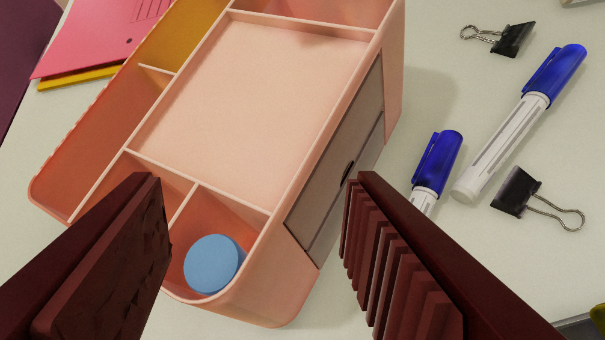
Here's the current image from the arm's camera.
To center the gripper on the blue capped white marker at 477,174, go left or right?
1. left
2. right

2

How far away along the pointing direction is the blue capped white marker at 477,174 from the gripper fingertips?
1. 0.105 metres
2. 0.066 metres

1

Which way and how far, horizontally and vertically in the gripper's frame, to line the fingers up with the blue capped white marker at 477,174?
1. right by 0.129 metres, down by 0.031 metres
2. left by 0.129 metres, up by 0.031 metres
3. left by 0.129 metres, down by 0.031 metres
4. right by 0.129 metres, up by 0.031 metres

1

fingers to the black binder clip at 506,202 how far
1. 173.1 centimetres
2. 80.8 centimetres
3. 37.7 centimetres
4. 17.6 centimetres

4

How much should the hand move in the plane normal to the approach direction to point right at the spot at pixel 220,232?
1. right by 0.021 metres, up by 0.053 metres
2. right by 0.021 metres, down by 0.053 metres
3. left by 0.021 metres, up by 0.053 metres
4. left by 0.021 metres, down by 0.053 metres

4

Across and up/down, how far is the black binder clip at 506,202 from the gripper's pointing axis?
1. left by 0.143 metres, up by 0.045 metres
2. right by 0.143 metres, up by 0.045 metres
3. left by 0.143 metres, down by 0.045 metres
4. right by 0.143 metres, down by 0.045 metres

4

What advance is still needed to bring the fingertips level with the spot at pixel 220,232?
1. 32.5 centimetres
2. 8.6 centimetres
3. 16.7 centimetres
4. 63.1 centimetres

2

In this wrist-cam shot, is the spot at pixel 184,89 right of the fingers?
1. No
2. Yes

1

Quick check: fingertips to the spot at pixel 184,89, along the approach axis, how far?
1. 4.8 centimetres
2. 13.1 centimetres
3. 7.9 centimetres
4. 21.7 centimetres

2

